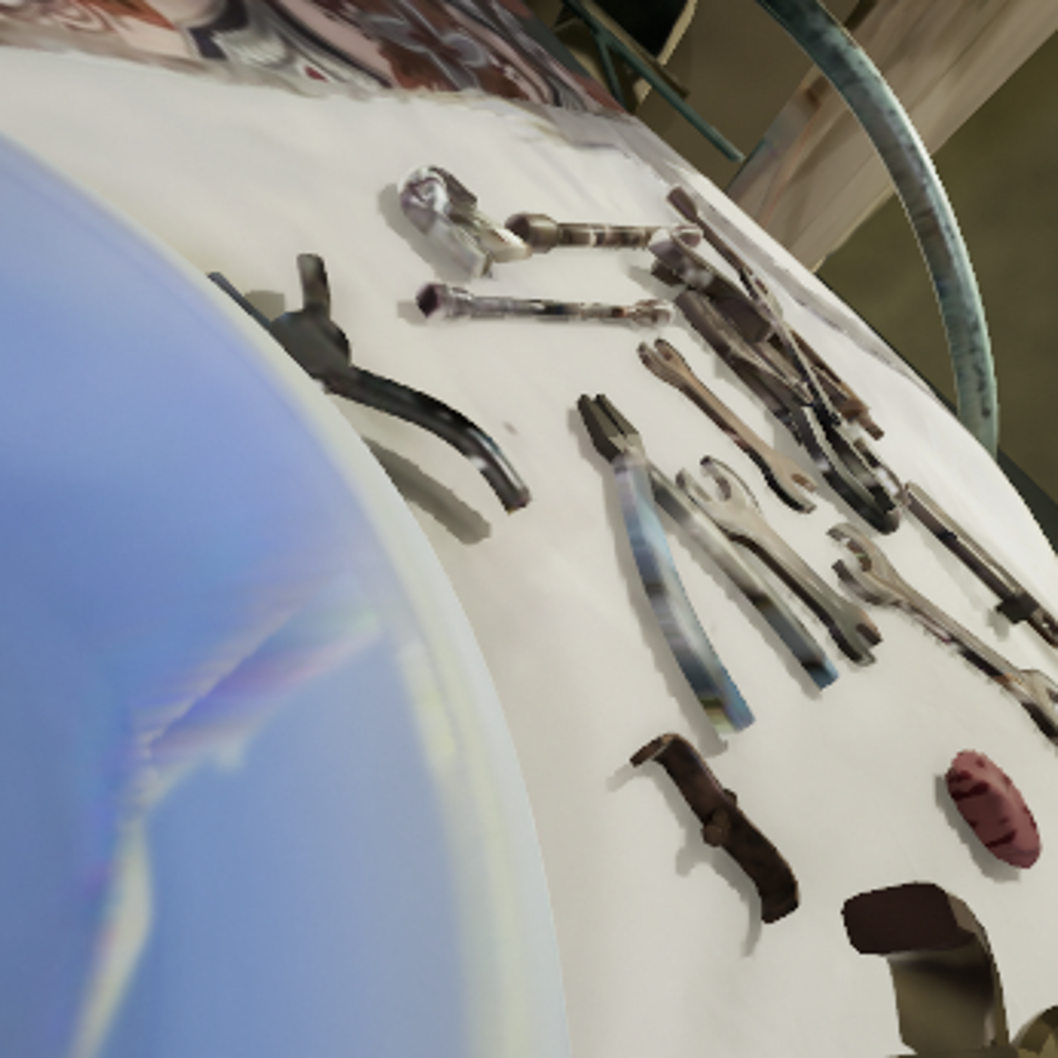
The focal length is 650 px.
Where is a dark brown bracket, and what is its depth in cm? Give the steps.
Location: (713, 796)
Opposite edges: (651, 740), (794, 910)
Size in pixels = √((794 - 651)² + (910 - 740)²) = 222 px
Real size ≈ 6.6 cm
Distance = focal length × real size / size in pixels = 650 × 6.6 / 222 = 19.3 cm
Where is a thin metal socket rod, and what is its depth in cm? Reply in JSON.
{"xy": [652, 316], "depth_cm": 40.8}
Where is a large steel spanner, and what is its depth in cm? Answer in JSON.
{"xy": [1032, 686], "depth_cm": 39.5}
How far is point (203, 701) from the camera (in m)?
0.131
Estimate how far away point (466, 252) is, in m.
0.333
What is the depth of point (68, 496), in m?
0.137
